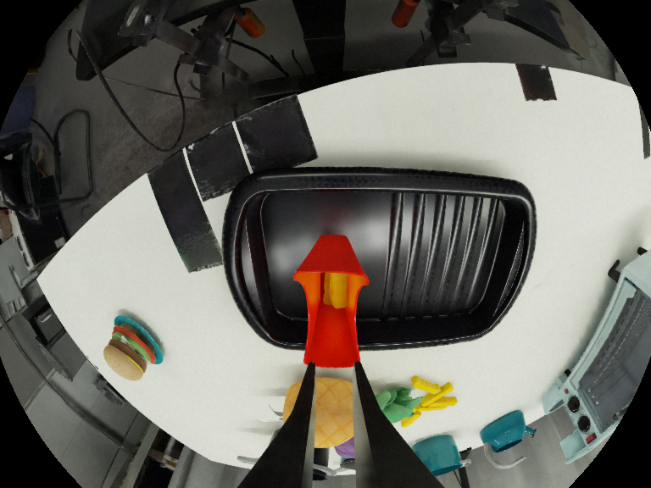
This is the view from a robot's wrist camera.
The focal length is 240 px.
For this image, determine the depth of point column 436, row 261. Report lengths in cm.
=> I'd estimate 18.3 centimeters.
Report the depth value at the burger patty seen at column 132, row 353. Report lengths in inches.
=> It's 8.5 inches away.
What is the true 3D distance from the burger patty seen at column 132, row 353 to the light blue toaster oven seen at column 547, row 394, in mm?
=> They're about 805 millimeters apart.
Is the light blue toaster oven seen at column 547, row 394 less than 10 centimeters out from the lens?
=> no
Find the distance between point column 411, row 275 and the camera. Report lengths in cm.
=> Depth: 18.8 centimeters.
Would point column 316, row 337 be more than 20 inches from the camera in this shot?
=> no
